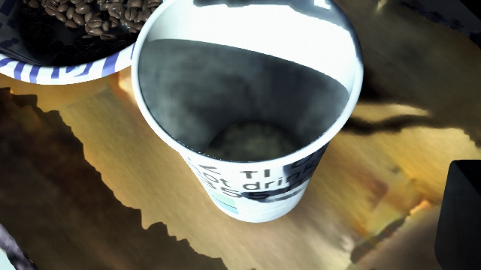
Q1. Where does the coffee bean at <59, 13> sit, left or right, with respect to the gripper? Format: JSON
A1. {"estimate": "left"}

Q2. What advance is still needed to bring the fingertips level with the coffee cup (mm)? Format: JSON
A2. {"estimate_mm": 182}

Q3. The spot at pixel <402, 260>: lateral and vertical shift needed to align the TCP (mm)? Format: JSON Use signs: + is right and up.
A3. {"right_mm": 87, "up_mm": -118}

Q4. I need to know whether the spot at pixel <16, 242> is less than 400 mm from the hand's fingertips. Format: JSON
A4. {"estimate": true}

Q5. If you want to line up with the coffee cup, is it a left or a right move? Format: JSON
A5. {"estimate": "right"}

Q6. How far ahead of your fingertips is the coffee bean at <59, 13>, counting only the way the gripper faces (mm)? Format: JSON
A6. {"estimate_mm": 251}

Q7. Could you tell me the side and height adjustment to line the gripper up with the spot at pixel <104, 193> (mm)? Format: JSON Count right and up as positive.
A7. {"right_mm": -73, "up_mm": -105}

